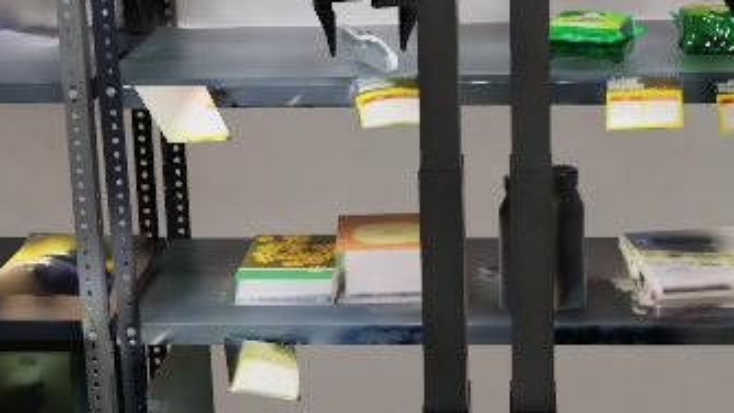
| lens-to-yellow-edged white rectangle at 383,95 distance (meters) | 2.22 |
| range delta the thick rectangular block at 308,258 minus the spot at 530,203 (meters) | 0.81 |
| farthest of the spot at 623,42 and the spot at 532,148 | spot at 623,42 |
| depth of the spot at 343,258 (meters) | 2.38 |
